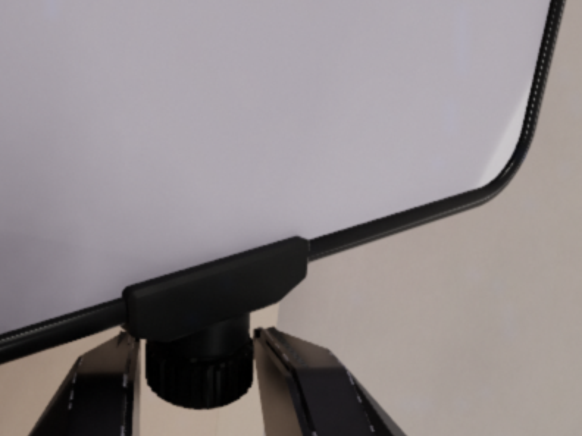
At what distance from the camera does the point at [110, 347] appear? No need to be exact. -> roughly 9 cm
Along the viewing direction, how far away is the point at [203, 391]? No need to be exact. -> roughly 9 cm
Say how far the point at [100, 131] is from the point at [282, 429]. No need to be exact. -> roughly 5 cm
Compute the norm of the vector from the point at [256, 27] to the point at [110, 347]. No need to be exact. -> roughly 5 cm
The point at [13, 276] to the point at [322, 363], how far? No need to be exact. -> roughly 4 cm
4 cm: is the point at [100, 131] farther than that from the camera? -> yep
